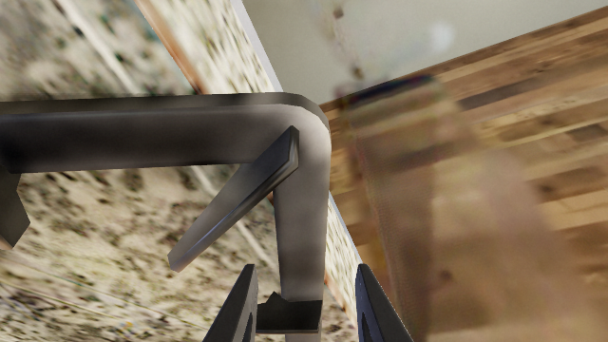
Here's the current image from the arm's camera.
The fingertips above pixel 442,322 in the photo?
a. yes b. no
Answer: a. yes
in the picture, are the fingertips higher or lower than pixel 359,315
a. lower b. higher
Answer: b. higher
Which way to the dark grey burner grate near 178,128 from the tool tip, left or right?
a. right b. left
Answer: b. left
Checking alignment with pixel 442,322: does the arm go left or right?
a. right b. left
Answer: a. right
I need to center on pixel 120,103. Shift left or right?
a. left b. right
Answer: a. left
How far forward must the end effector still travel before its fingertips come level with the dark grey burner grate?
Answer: 0.7 cm
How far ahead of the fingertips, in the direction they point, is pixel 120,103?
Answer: 1.1 cm
